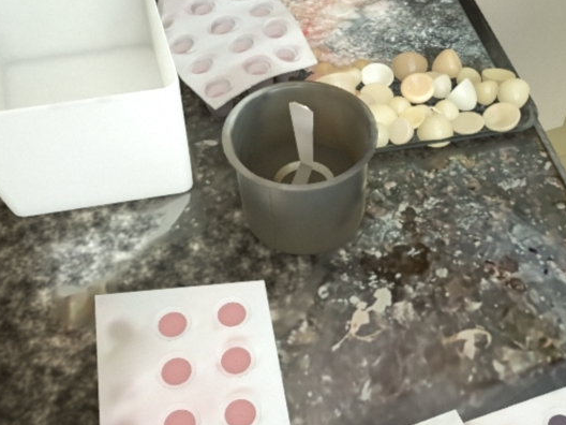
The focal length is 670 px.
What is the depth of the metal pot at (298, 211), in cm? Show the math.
True size ≈ 20.2 cm
Opposite edges: (283, 82), (335, 247)
Apparent size = √((335 − 283)² + (247 − 82)²) = 173 px
Distance = focal length × true size ÷ apparent size = 670 × 20.2 ÷ 173 = 78.2 cm
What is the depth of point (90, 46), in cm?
103.1
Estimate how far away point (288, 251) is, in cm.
79.6
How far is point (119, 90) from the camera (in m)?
0.98
